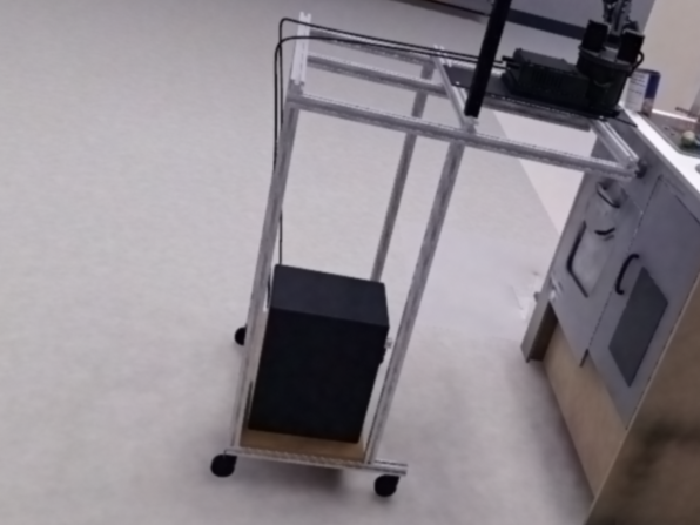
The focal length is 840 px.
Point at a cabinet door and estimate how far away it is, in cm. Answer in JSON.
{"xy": [619, 337], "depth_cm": 164.7}
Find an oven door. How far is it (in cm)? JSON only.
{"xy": [594, 248], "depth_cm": 187.6}
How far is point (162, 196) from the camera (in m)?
2.435
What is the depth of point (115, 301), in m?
1.919
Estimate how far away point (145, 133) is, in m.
2.803
